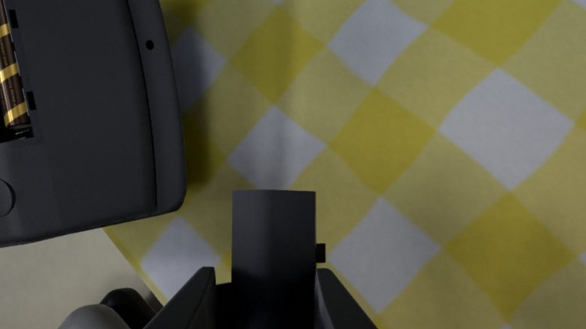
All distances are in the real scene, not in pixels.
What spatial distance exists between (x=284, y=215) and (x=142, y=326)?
72.4 cm

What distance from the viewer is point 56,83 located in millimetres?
165

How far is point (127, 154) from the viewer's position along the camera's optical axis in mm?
173

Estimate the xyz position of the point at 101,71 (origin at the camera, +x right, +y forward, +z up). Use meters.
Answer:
(-0.064, 0.170, 0.031)

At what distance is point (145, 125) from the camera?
176mm

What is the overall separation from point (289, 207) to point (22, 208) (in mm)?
95

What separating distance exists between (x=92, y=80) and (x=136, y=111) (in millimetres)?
17

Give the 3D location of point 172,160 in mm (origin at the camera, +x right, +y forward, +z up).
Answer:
(-42, 181, 1)

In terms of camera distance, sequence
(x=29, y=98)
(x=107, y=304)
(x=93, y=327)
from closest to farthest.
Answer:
(x=29, y=98) < (x=93, y=327) < (x=107, y=304)

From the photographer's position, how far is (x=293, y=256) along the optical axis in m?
0.12

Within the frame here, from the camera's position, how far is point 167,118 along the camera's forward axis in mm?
180

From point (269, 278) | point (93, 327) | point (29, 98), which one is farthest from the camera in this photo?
point (93, 327)

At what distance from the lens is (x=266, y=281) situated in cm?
11.2

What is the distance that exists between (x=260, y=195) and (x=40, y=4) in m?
0.11

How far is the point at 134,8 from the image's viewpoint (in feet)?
0.58

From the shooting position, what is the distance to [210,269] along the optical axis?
108 mm

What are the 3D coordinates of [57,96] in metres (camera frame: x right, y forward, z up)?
(-0.076, 0.165, 0.022)

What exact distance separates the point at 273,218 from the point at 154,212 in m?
0.08

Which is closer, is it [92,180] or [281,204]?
[281,204]

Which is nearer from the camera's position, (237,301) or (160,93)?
(237,301)

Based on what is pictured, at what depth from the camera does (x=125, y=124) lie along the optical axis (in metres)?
0.17

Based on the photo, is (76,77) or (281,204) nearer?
(281,204)

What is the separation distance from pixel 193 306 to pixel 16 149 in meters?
0.10
